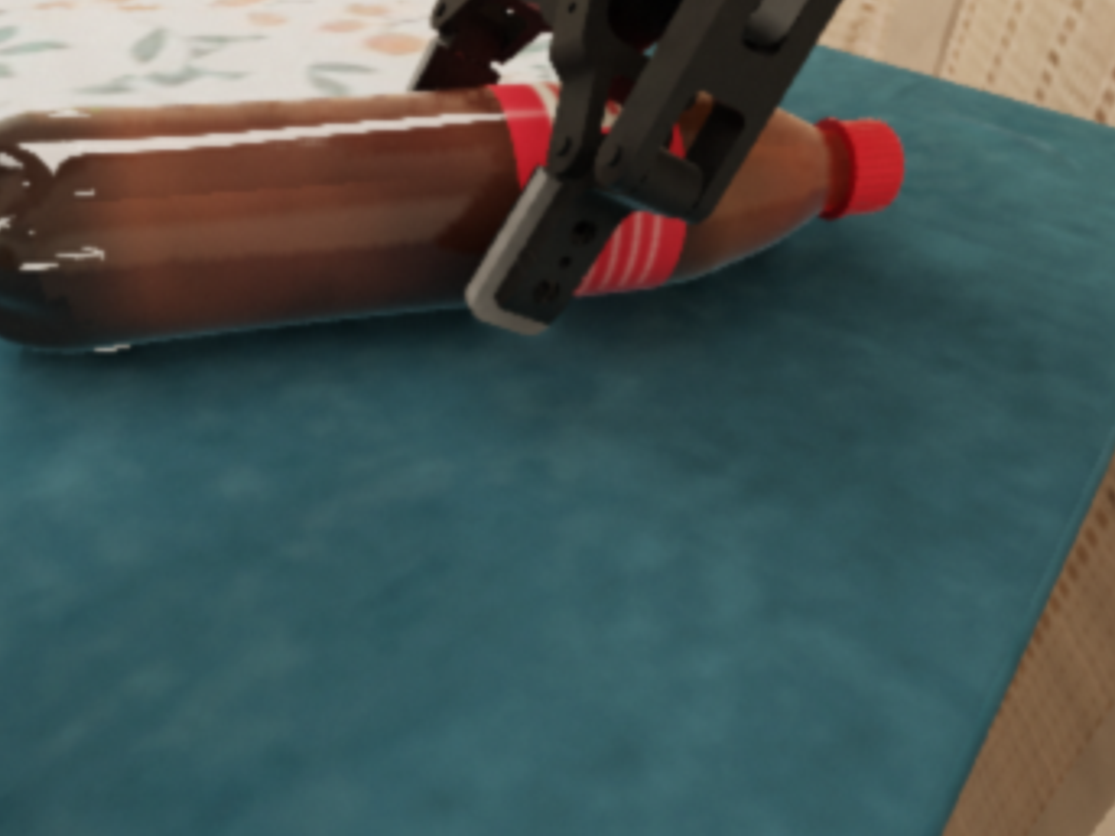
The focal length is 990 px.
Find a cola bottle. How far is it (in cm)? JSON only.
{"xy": [47, 252], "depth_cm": 21.2}
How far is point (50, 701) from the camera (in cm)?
16.7
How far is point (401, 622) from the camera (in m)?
0.186
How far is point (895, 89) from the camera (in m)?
0.451
